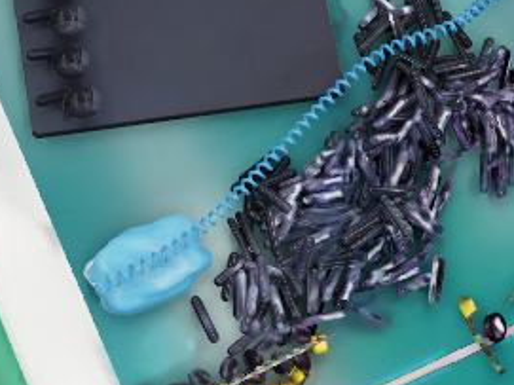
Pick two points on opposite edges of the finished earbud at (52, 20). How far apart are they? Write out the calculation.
Actual span ≈ 3.6 cm
Opposite edges: (24, 20), (84, 20)
Span in the image = 84 - 24 = 60 px
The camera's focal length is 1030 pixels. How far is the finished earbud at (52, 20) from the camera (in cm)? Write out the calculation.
Depth = focal length · actual span / span in the image = 1030 · 3.6 / 60 = 61.8 cm
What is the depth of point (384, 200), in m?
0.585
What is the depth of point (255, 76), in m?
0.605
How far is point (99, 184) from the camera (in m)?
0.585
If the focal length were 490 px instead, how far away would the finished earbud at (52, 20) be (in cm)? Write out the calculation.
Depth = focal length · actual span / span in the image = 490 · 3.6 / 60 = 29.4 cm
